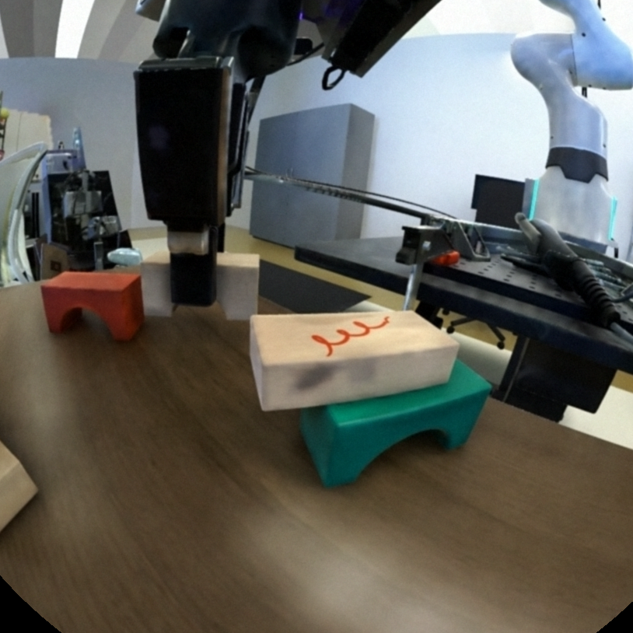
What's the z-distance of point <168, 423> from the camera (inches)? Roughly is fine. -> ~4 inches
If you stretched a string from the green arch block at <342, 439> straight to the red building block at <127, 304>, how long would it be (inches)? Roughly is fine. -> ~5 inches
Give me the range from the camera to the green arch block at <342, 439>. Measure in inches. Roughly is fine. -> ~3 inches
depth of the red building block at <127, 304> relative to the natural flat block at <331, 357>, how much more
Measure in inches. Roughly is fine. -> ~3 inches
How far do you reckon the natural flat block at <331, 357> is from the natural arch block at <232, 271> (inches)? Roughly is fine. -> ~3 inches
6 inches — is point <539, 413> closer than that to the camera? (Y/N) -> N
